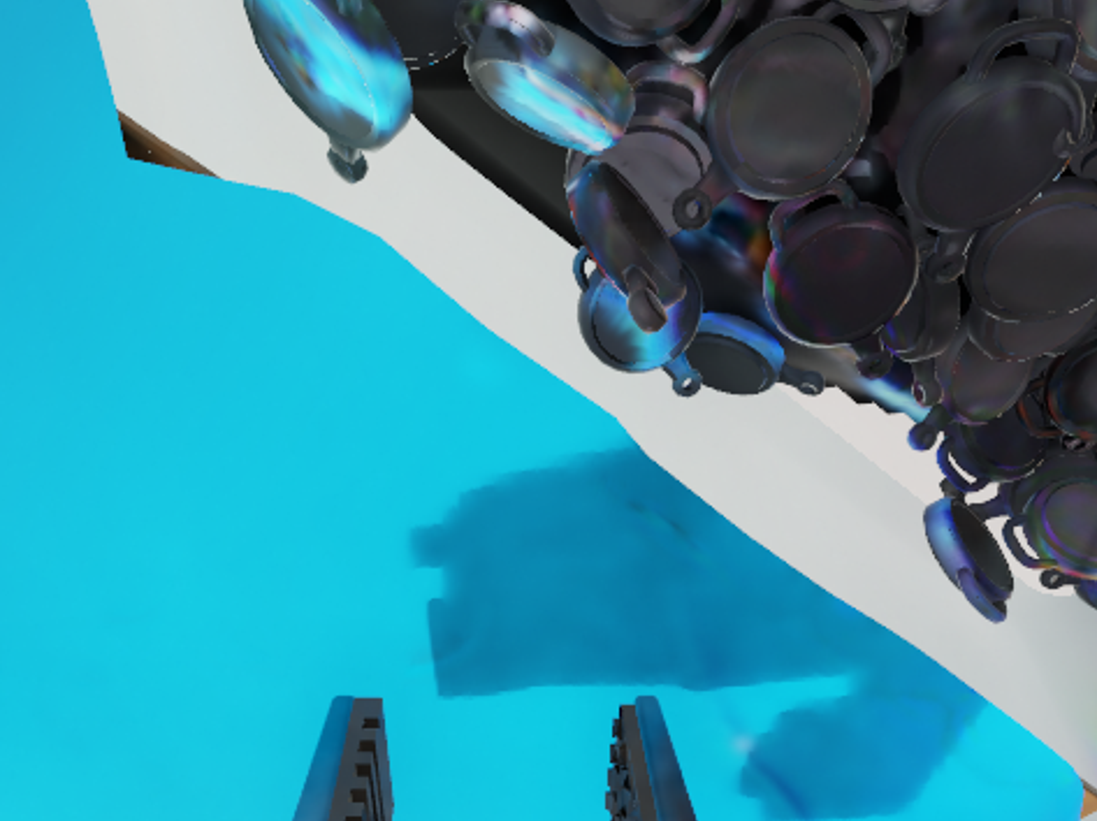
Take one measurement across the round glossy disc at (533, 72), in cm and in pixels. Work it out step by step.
Physical span: about 2.6 cm
Endpoints: (459, 34), (628, 122)
Span in pixels = sqrt((628 - 459)^2 + (122 - 34)^2) = 191 px
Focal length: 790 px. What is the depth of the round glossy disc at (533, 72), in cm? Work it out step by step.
Depth = focal length * physical span / span in pixels = 790 * 2.6 / 191 = 10.8 cm
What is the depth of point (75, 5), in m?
0.080
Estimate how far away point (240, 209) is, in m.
0.092
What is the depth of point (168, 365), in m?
0.102
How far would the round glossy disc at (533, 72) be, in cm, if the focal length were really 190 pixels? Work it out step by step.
Depth = focal length * physical span / span in pixels = 190 * 2.6 / 191 = 2.6 cm
